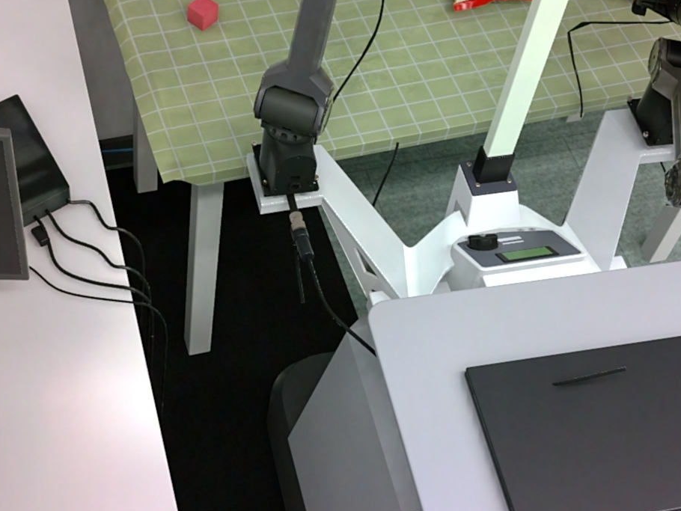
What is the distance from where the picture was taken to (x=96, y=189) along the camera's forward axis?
68.80 inches

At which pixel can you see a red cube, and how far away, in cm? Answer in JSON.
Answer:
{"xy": [196, 14], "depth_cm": 196.8}

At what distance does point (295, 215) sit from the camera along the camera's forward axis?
1.722 m

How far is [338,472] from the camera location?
195.1 cm

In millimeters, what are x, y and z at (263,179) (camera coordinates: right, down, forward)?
(-110, -108, 1741)

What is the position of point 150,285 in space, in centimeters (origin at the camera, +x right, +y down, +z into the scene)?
(-39.5, 6.2, 255.0)

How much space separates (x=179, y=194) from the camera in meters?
2.693

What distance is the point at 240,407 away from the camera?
2.416 m

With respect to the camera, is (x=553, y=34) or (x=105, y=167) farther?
(x=105, y=167)

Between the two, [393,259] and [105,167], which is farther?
[105,167]

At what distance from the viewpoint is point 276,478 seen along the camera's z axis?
7.678 ft

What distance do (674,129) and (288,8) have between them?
2.214 ft

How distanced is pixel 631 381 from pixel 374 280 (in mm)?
409

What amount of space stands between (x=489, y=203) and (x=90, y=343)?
0.614 meters

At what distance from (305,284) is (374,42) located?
72.1cm

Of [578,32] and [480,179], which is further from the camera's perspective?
[578,32]

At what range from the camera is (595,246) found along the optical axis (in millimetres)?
1868

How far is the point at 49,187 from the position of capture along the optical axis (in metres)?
1.695
